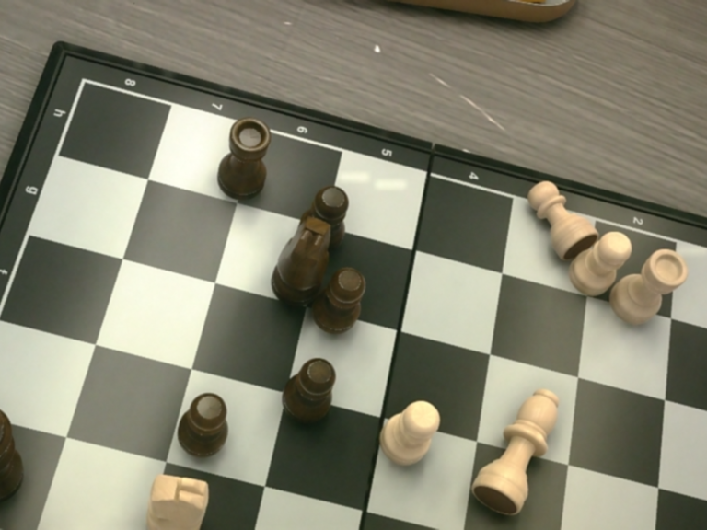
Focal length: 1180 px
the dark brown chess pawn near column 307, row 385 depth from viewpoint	36 cm
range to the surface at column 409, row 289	41 cm
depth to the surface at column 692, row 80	49 cm
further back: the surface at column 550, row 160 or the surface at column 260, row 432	The surface at column 550, row 160
